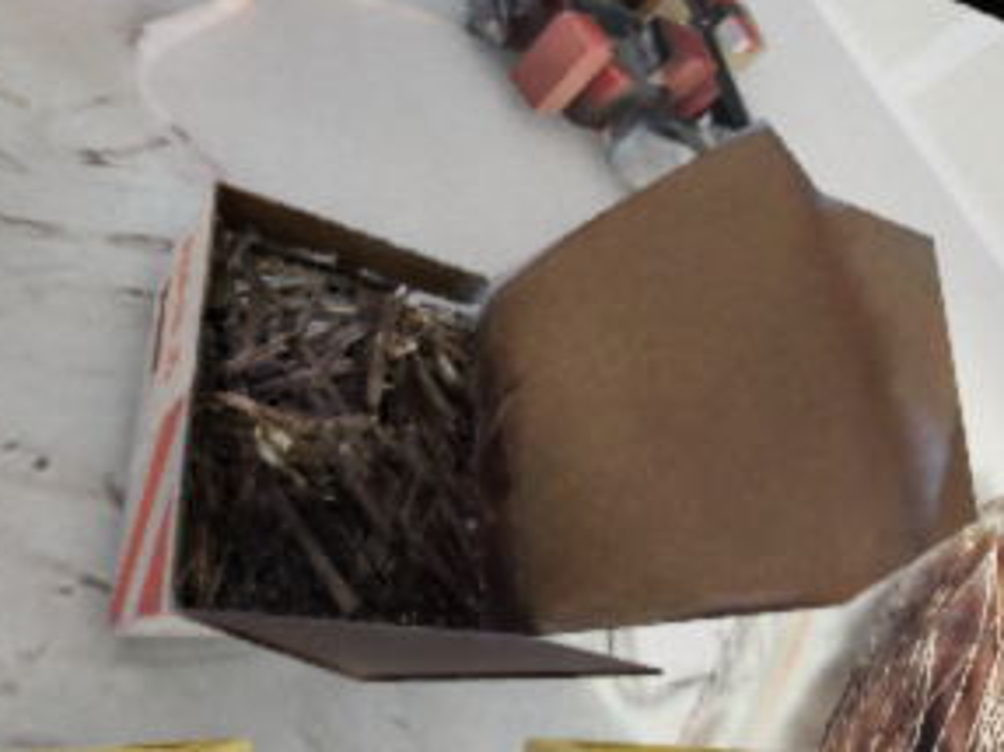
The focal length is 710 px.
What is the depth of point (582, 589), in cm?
16.1
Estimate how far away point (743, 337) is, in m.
0.160
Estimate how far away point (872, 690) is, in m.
0.271
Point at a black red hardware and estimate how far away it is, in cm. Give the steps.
Pixel: (526, 12)
Endpoints: (472, 4), (676, 97)
Span in pixels = sqrt((676 - 472)**2 + (97 - 4)**2) = 224 px
True span ~ 11.1 cm
Distance from the camera = focal length * true span / span in pixels = 710 * 11.1 / 224 = 35.2 cm
